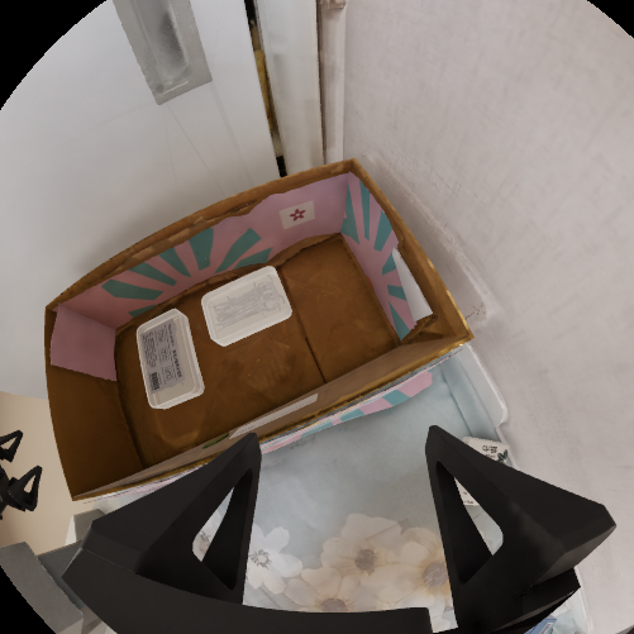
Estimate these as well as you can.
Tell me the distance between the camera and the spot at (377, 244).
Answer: Roughly 22.1 cm from the viewpoint.
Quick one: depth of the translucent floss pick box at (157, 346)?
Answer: Looks like 25.3 cm.
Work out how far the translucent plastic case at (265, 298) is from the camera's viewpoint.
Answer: That's 26.1 cm.
